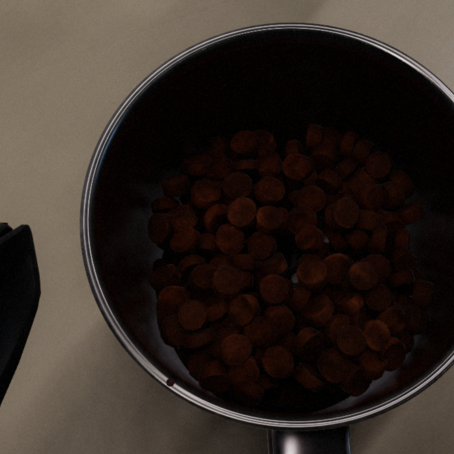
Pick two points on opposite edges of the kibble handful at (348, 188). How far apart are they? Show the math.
Actual size ≈ 3.2 cm
Edge pixels: (291, 192), (413, 185)
Size in pixels = sqrt((413 - 291)^2 + (192 - 185)^2) = 122 px
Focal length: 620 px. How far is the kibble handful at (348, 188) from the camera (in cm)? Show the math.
Distance from the camera = focal length * actual size / size in pixels = 620 * 3.2 / 122 = 16.3 cm
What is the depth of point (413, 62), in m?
0.13
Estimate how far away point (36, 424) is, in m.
0.18
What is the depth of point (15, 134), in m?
0.21
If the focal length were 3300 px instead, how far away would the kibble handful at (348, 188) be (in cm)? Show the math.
Distance from the camera = focal length * actual size / size in pixels = 3300 * 3.2 / 122 = 86.6 cm
